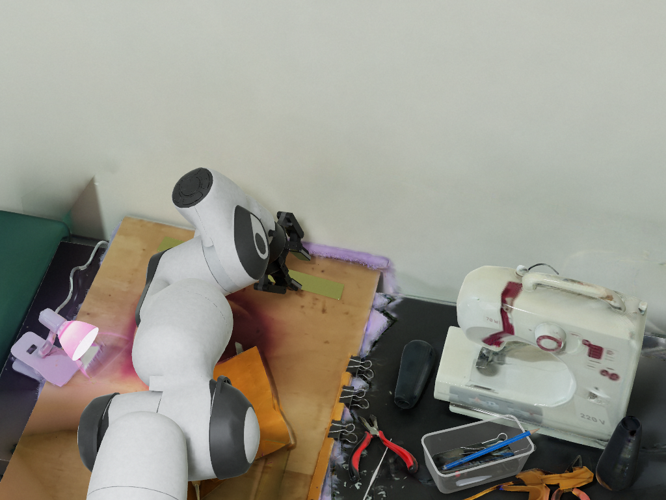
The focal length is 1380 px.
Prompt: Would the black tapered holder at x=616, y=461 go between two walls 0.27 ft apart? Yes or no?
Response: Yes.

